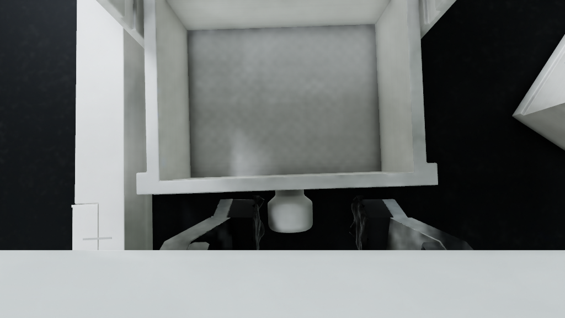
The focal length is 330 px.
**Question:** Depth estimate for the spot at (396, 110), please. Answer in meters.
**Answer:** That's 0.135 meters.

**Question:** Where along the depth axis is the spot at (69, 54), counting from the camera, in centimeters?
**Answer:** That's 16.8 centimeters.

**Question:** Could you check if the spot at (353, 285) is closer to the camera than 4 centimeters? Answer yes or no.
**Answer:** No.

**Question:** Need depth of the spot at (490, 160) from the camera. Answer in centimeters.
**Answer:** Estimated at 16.2 centimeters.

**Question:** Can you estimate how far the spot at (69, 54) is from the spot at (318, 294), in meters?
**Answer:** 0.174 meters

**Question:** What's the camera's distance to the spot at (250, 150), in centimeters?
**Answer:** Roughly 15.9 centimeters from the viewpoint.

